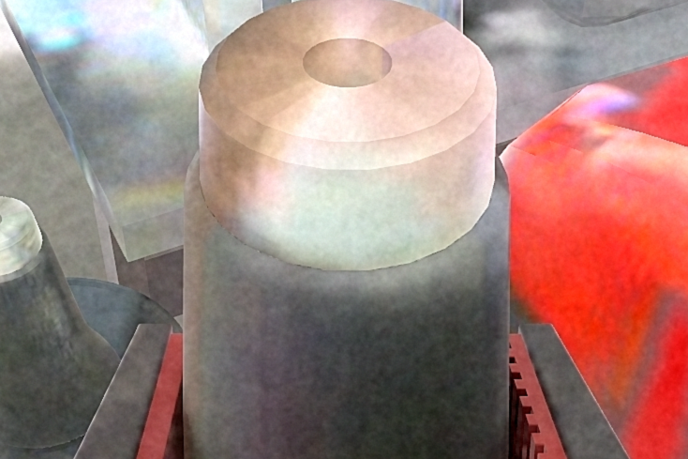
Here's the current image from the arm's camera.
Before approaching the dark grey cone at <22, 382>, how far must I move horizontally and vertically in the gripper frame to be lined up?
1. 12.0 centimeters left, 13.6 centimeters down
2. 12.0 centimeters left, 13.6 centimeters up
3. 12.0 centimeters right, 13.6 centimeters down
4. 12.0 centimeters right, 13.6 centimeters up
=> 1
